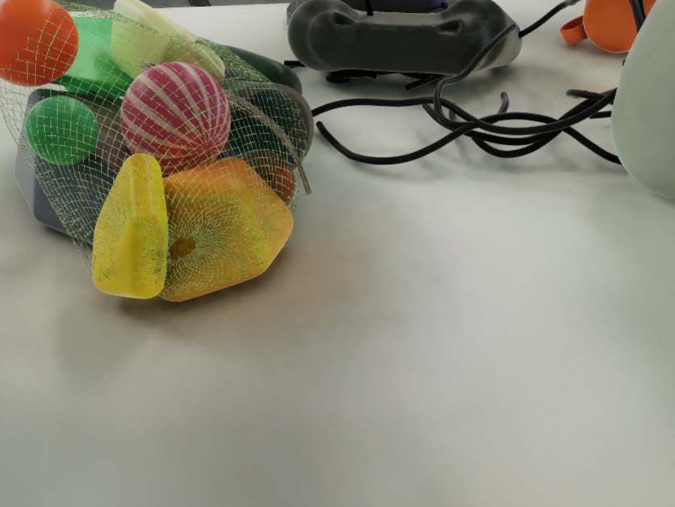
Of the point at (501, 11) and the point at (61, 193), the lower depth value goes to the point at (61, 193).
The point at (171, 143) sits 41.1 cm from the camera.
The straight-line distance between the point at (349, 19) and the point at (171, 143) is 25.5 cm.
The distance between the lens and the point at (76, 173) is 43.8 cm.
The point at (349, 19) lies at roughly 63.2 cm from the camera.
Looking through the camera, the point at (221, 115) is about 40.0 cm away.
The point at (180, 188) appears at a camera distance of 38.6 cm.
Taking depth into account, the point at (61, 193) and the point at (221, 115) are 9.1 cm apart.
